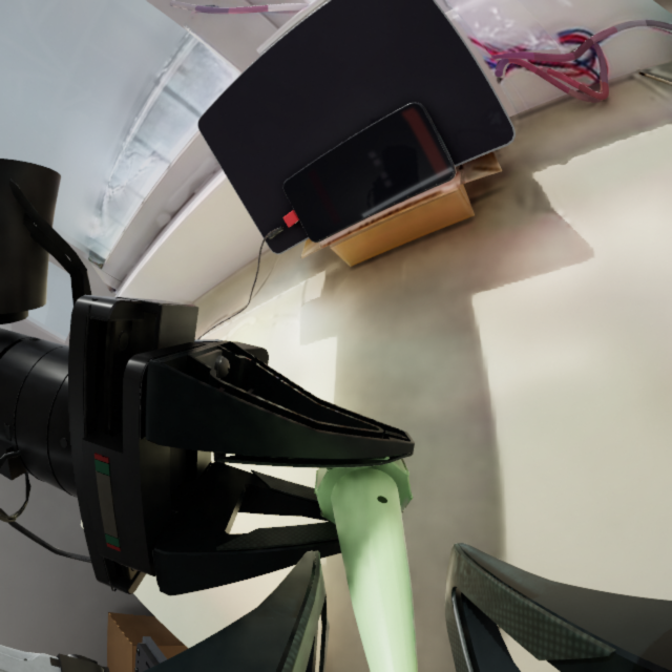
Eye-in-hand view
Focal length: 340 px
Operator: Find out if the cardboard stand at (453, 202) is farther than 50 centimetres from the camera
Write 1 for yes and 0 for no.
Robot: 0
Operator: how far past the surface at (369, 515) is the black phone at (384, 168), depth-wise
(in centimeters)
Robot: 18.9 centimetres.
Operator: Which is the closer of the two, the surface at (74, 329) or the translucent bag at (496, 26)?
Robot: The surface at (74, 329).
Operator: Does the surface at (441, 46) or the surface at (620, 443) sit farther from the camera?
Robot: The surface at (441, 46).
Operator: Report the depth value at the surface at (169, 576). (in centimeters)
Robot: 7.4 centimetres.
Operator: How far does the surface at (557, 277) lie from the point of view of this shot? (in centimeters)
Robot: 20.3 centimetres.
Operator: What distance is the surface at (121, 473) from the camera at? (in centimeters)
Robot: 7.1 centimetres.
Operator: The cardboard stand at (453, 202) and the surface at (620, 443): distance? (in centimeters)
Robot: 23.2 centimetres.
